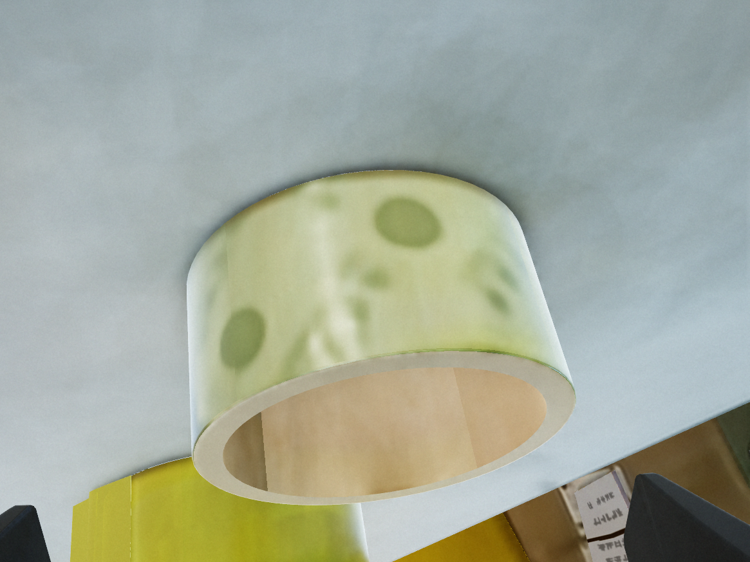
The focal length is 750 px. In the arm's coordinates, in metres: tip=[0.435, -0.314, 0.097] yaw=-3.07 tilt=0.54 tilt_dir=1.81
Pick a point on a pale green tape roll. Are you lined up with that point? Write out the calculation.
Pale green tape roll: pixel (321, 315)
Spot straight below the gripper: (284, 146)
Error right in the image ≈ 0.003 m
Error up in the image ≈ -0.011 m
Image right, in the arm's axes = (cos(yaw), sin(yaw)) = (cos(-3.07), sin(-3.07)) = (-0.997, -0.072)
Image up, in the arm's axes = (-sin(yaw), cos(yaw)) = (0.072, -0.997)
Move = error right × image right + error up × image up = 0.003 × (-0.997, -0.072) + (-0.011) × (0.072, -0.997) = (-0.004, 0.011) m
Target = tip + move = (0.435, -0.314) + (-0.004, 0.011) = (0.431, -0.303) m
Distance to move = √((-0.004)² + 0.011²) = 0.012 m
Lined up (within 0.02 m)? 0.012 < 0.02, so yes
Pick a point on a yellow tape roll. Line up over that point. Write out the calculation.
Yellow tape roll: pixel (208, 544)
Spot straight below the gripper: (284, 146)
Error right in the image ≈ -0.043 m
Error up in the image ≈ -0.159 m
Image right, in the arm's axes = (cos(yaw), sin(yaw)) = (cos(-3.07), sin(-3.07)) = (-0.997, -0.072)
Image up, in the arm's axes = (-sin(yaw), cos(yaw)) = (0.072, -0.997)
Move = error right × image right + error up × image up = -0.043 × (-0.997, -0.072) + (-0.159) × (0.072, -0.997) = (0.031, 0.162) m
Target = tip + move = (0.435, -0.314) + (0.031, 0.162) = (0.466, -0.152) m
Distance to move = √(0.031² + 0.162²) = 0.165 m
Lined up before moving (within 0.02 m)? 0.165 ≥ 0.02, so no
